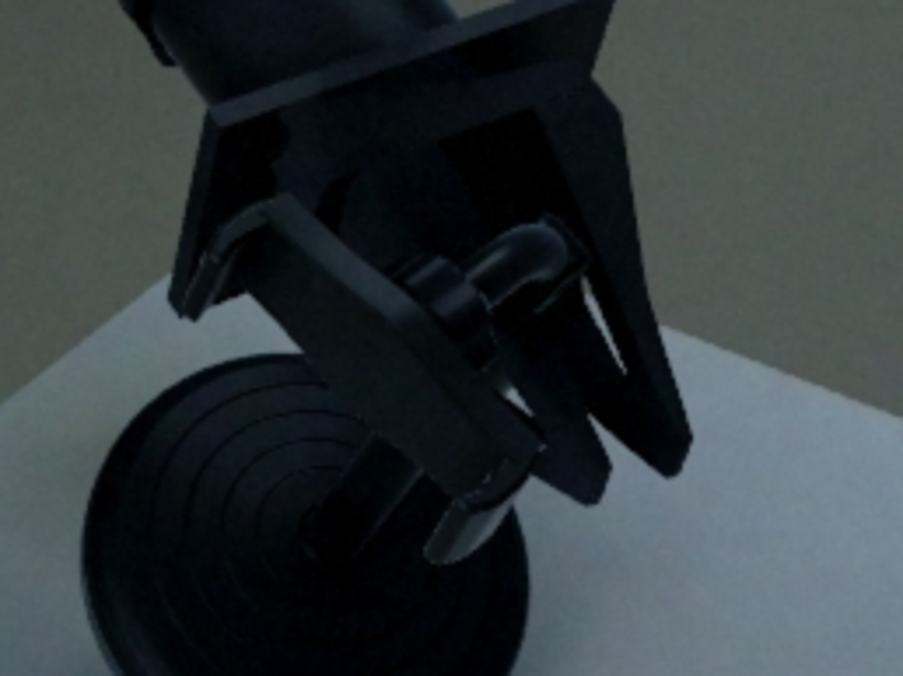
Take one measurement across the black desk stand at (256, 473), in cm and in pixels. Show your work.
Physical size ≈ 10.4 cm
Opposite edges: (109, 448), (517, 519)
Size in the image = sqrt((517 - 109)^2 + (519 - 448)^2) = 414 px
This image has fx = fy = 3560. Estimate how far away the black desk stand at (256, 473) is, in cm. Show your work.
Distance from the camera = focal length * physical size / size in the image = 3560 * 10.4 / 414 = 89.4 cm
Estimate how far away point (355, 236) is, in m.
0.74
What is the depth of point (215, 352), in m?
1.02
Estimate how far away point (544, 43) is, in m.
0.79
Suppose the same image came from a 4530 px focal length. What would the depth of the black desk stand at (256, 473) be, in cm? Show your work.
Distance from the camera = focal length * physical size / size in the image = 4530 * 10.4 / 414 = 113.8 cm
